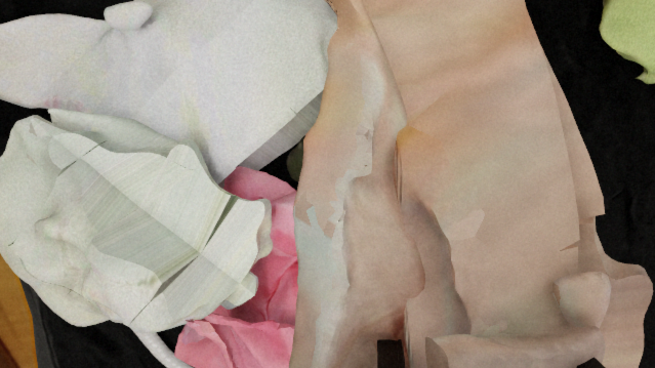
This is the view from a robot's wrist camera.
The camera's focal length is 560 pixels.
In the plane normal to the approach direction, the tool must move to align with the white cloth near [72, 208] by 7.5 inches to the left and 1.2 inches up.
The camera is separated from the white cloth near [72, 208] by 11.9 inches.
